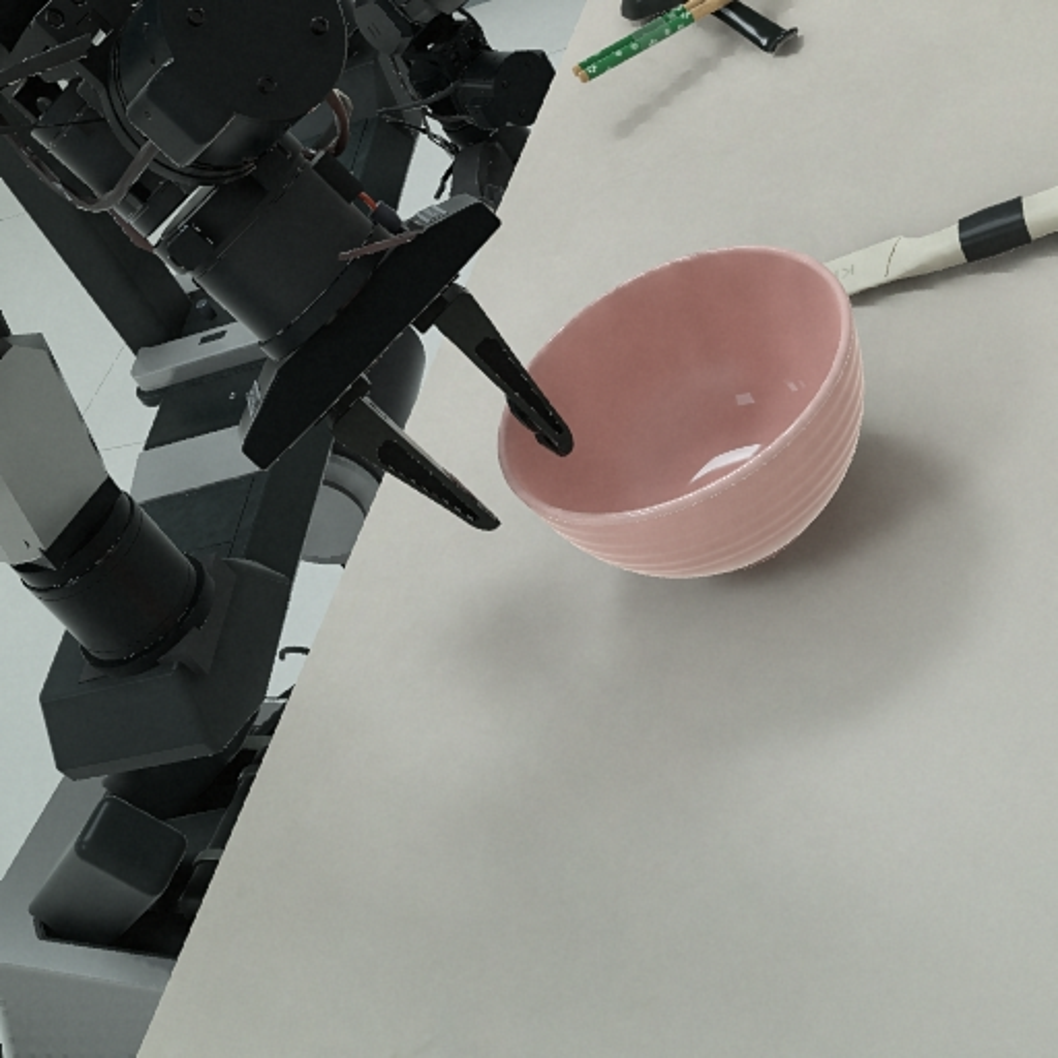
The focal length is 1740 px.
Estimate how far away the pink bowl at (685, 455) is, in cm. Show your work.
True size ≈ 13.7 cm
Edge pixels: (570, 541), (834, 277)
Size in the image = √((834 - 570)² + (541 - 277)²) = 373 px
Distance = focal length · true size / size in the image = 1740 · 13.7 / 373 = 63.9 cm
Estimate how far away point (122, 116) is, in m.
0.535
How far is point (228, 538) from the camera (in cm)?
115.0
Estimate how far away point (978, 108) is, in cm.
79.6
